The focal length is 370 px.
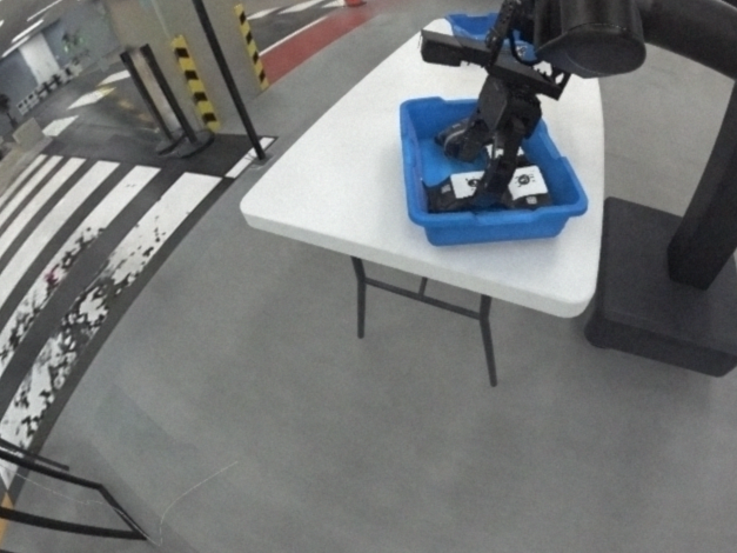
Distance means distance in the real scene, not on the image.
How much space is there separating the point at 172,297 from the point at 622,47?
1.777 m

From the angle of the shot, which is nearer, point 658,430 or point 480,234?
point 480,234

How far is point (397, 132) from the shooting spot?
26.88 inches

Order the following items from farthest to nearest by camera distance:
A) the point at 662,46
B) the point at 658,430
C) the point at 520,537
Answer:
the point at 658,430 → the point at 520,537 → the point at 662,46

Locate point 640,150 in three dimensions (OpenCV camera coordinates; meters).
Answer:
(1.615, -0.749, 1.664)

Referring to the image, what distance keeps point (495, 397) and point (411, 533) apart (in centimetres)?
49.5

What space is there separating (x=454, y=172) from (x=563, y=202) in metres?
0.196

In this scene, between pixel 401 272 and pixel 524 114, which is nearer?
pixel 524 114

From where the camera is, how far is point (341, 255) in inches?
59.88

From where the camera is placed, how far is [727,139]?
0.546m

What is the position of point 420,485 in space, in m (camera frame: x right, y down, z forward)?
(0.151, 0.614, 0.949)

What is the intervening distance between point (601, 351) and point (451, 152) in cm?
96.0

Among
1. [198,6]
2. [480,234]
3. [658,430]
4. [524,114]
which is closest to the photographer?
[524,114]

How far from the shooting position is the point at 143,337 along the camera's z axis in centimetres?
143.6

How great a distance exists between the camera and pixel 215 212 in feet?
6.112

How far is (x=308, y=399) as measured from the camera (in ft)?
3.837

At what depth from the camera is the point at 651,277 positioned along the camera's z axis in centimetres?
91.8

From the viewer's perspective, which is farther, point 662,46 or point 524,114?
point 524,114

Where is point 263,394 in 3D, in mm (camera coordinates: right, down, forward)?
(-367, 414, 1201)

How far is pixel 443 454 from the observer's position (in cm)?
99.3

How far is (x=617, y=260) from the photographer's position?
98.6 centimetres

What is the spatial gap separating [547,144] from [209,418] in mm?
1301

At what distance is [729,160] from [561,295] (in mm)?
707
